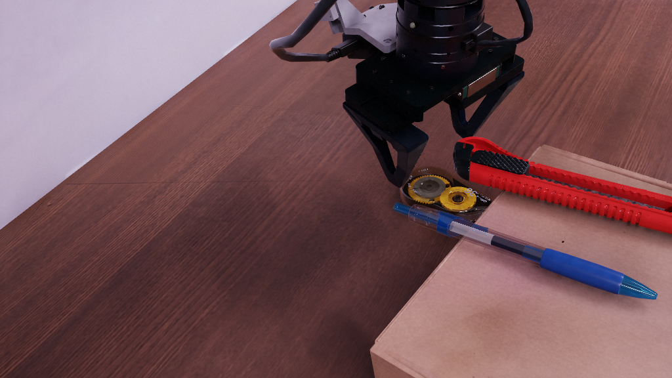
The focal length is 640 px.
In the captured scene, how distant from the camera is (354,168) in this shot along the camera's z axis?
594 millimetres

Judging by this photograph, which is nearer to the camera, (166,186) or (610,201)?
(610,201)

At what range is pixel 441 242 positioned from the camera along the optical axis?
0.507 meters

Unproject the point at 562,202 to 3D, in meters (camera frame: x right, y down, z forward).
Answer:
(0.131, 0.008, 0.371)

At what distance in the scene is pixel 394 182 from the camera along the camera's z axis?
0.501 meters

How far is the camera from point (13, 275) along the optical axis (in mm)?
544

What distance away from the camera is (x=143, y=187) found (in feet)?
2.021

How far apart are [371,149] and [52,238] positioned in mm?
303

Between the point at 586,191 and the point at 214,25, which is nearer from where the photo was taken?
the point at 586,191

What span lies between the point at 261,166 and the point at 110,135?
0.600ft

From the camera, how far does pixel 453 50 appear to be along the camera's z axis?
1.361 ft

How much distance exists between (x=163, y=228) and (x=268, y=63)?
29.1cm

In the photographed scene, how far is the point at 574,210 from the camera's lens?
37.3 centimetres

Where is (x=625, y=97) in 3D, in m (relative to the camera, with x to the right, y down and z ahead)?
(0.283, -0.089, 0.624)

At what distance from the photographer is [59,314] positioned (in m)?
0.501

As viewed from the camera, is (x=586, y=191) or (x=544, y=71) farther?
(x=544, y=71)

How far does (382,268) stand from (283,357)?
0.343 ft
